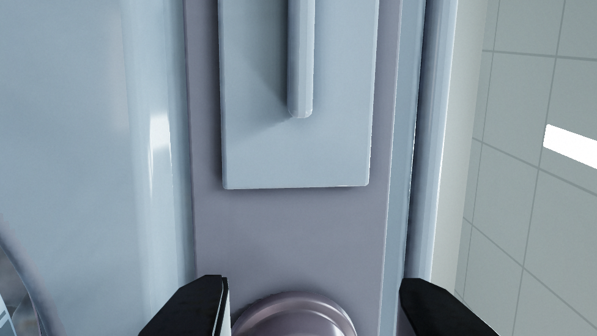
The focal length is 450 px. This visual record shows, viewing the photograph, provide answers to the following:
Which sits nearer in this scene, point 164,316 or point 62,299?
point 164,316

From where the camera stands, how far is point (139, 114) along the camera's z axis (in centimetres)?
12.9

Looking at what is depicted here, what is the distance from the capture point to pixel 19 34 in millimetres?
118

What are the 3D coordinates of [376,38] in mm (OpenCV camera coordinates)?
(24, -41, 141)

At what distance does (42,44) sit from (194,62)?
0.136 feet

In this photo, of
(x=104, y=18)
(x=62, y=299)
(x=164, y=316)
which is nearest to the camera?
(x=164, y=316)

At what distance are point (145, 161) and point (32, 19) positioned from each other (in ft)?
0.157

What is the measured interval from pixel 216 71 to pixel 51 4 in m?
0.048

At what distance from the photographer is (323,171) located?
0.151 m

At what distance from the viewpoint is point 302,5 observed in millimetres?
124

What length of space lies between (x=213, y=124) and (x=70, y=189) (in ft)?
0.152

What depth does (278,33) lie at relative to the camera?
0.447ft

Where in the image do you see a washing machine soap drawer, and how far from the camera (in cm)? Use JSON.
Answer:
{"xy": [270, 105], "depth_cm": 14.2}

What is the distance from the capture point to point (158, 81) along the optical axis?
0.136 m

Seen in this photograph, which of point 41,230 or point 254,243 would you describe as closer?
point 41,230

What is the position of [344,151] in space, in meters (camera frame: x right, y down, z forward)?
(0.015, -0.006, 0.150)

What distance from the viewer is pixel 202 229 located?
0.156 metres

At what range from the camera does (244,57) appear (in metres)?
0.137
